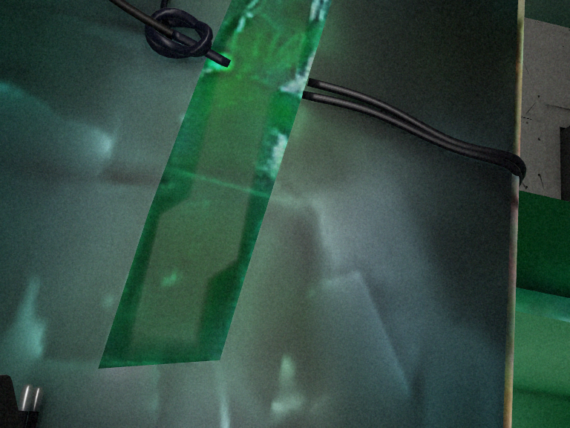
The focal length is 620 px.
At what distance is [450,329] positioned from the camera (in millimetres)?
282

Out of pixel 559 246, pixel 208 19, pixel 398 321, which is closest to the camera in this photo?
pixel 398 321

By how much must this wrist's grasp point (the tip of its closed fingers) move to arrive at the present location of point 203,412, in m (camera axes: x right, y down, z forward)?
(-0.036, 0.052, 0.155)

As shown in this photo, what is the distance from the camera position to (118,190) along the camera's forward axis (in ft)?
0.90

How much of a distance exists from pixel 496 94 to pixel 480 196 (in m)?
0.06

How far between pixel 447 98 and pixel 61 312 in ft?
0.70

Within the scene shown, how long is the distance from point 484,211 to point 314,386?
4.74 inches

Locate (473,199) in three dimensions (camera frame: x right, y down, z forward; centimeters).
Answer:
(9.3, -0.7, 30.4)

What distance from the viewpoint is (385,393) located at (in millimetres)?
267

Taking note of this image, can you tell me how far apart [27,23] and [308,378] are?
20.8 cm

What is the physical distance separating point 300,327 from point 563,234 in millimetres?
272

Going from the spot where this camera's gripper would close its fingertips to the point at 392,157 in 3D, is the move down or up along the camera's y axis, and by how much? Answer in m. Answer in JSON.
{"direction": "up", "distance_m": 0.056}

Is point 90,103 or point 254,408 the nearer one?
point 254,408

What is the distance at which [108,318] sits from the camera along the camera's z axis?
0.26 meters

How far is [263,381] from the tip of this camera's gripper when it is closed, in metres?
0.17

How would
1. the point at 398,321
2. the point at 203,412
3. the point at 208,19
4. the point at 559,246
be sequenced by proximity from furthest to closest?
the point at 559,246 → the point at 208,19 → the point at 398,321 → the point at 203,412

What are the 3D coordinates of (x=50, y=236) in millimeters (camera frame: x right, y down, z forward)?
(-99, 10, 262)

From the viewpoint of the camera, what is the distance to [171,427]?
0.813 feet

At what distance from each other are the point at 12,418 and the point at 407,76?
269 millimetres

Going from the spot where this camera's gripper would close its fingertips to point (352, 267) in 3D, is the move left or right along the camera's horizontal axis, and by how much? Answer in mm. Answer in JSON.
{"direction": "right", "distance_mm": 28}

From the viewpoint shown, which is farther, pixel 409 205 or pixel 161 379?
pixel 409 205

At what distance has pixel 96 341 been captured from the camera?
0.829 feet

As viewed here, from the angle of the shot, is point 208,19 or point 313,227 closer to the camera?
point 313,227

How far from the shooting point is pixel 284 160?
11.52 inches

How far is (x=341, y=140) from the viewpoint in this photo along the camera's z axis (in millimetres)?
301

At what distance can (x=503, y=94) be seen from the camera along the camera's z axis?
0.33m

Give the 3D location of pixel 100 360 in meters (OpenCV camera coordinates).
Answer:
(-0.075, 0.059, 0.251)
